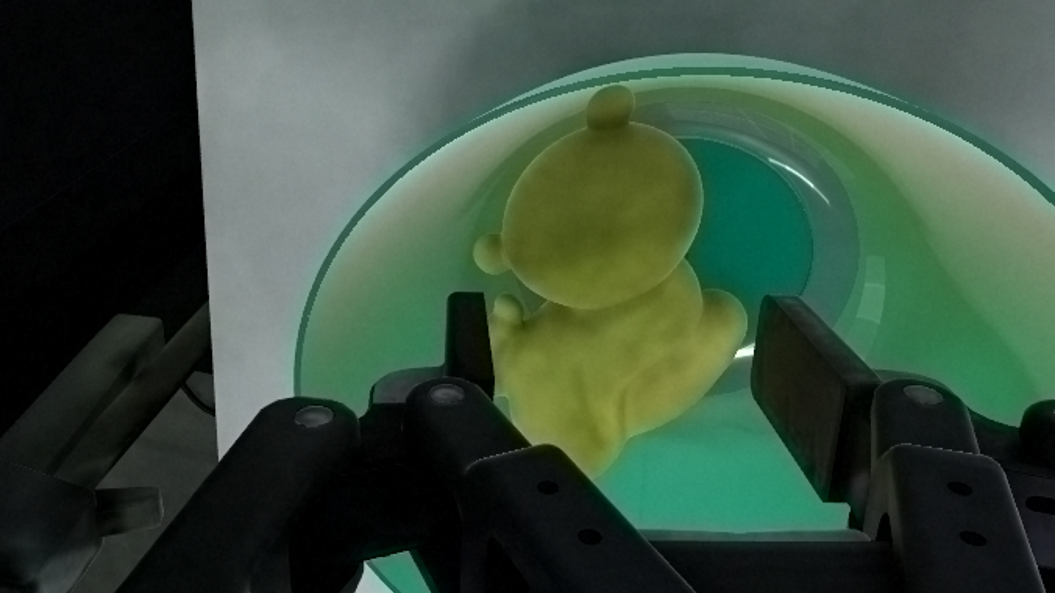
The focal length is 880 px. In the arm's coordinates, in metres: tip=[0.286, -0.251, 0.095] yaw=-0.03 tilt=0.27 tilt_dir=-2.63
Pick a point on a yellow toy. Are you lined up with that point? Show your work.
Yellow toy: at (581, 350)
Going straight down, the gripper lands at: (622, 276)
Error right in the image ≈ -0.007 m
Error up in the image ≈ -0.025 m
Image right, in the arm's axes = (cos(yaw), sin(yaw)) = (cos(-0.03), sin(-0.03)) = (1.000, -0.030)
Image up, in the arm's axes = (-sin(yaw), cos(yaw)) = (0.030, 1.000)
Move = error right × image right + error up × image up = -0.007 × (1.000, -0.030) + (-0.025) × (0.030, 1.000) = (-0.008, -0.025) m
Goal = tip + move = (0.286, -0.251) + (-0.008, -0.025) = (0.278, -0.276) m
Distance to move = √((-0.008)² + (-0.025)²) = 0.026 m
Lined up (within 0.02 m)? 0.026 ≥ 0.02, so no
